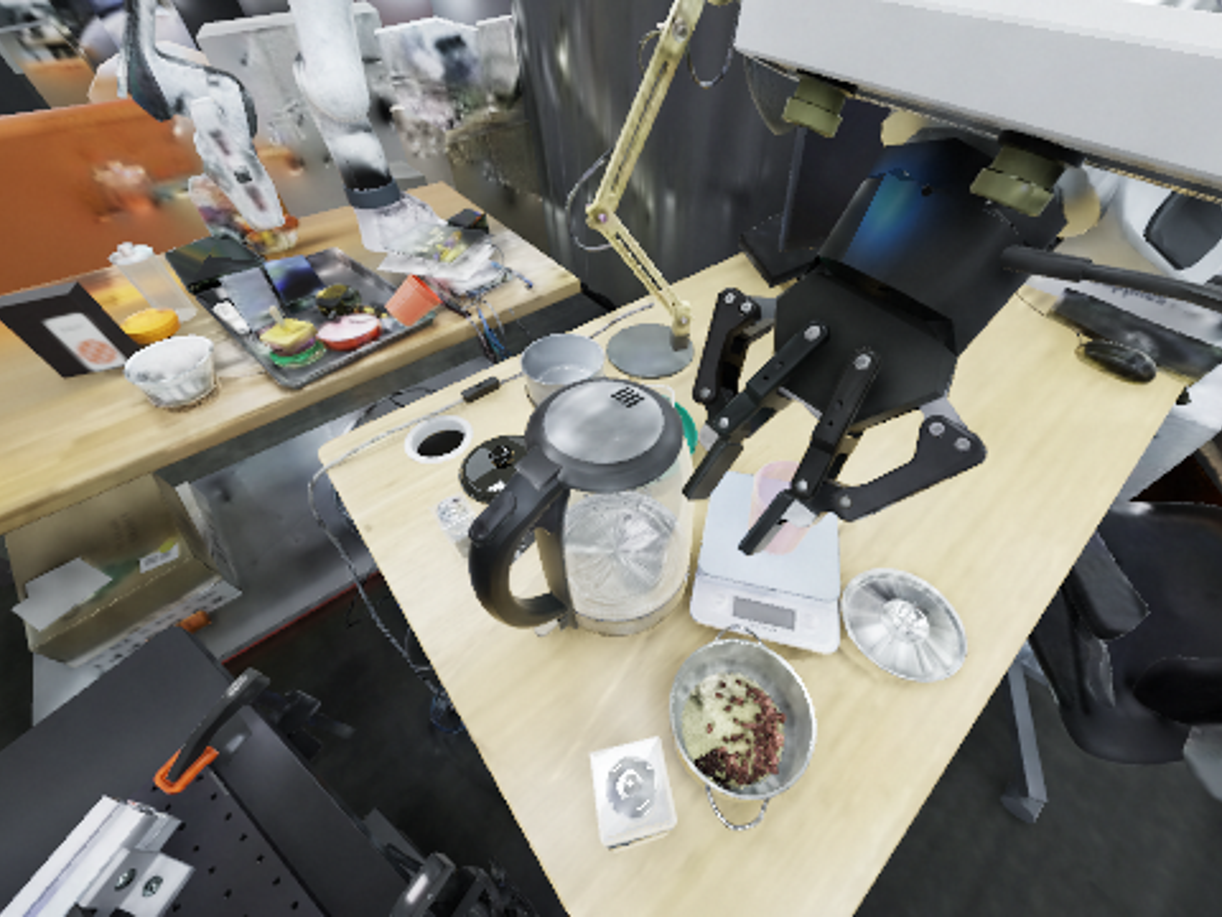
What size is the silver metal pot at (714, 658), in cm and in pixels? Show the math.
Real size ~ 12.3 cm
Edge pixels: (689, 774), (793, 670)
Size in the image = sqrt((793 - 689)**2 + (774 - 670)**2) = 147 px
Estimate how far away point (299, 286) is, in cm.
105.6
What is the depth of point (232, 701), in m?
0.441
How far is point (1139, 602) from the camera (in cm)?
63.5
